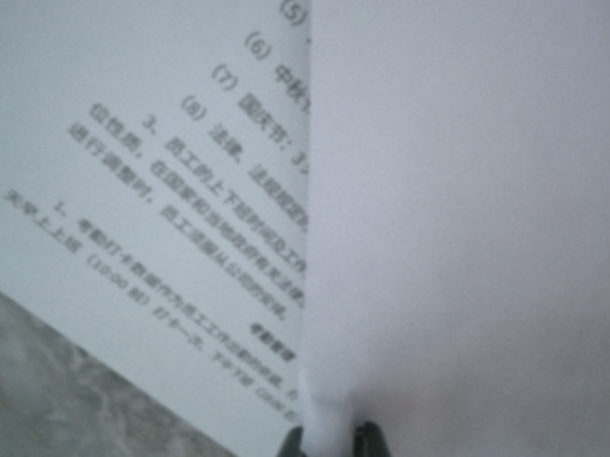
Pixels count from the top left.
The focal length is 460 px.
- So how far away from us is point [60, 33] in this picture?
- Point [60, 33] sits about 9.7 centimetres away.
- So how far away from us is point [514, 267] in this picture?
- Point [514, 267] sits about 8.9 centimetres away.
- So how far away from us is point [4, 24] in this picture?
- Point [4, 24] sits about 9.8 centimetres away.
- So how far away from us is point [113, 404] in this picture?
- Point [113, 404] sits about 15.5 centimetres away.
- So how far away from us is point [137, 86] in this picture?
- Point [137, 86] sits about 10.1 centimetres away.
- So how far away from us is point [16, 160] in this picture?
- Point [16, 160] sits about 11.3 centimetres away.
